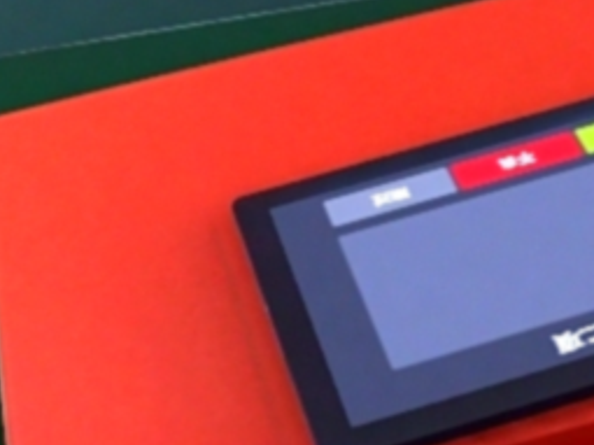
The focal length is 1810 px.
What's the z-distance of the point at (x=145, y=12) from the camera?
96.8 centimeters.
Compare the depth of the point at (x=313, y=12) and the point at (x=122, y=299). Which is farther?
The point at (x=313, y=12).
the camera and the point at (x=576, y=418) more than 100 centimeters apart?
No.
The point at (x=520, y=101) is how far from the camera?
83.0 centimeters.
the point at (x=57, y=68) vs the point at (x=341, y=182), which is further away
The point at (x=57, y=68).
